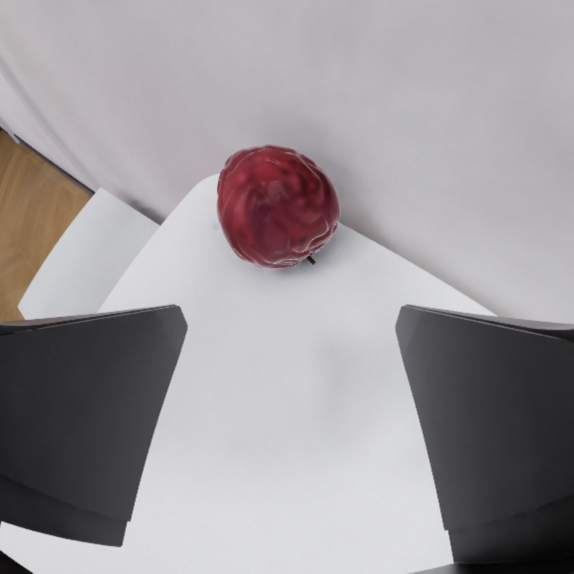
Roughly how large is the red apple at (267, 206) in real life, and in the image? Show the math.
Physical size ≈ 6.5 cm
Opposite edges: (216, 206), (339, 206)
Size in the image = 339 − 216 = 123 px
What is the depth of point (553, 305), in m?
0.16
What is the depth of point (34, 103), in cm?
39.6
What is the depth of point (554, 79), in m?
0.06
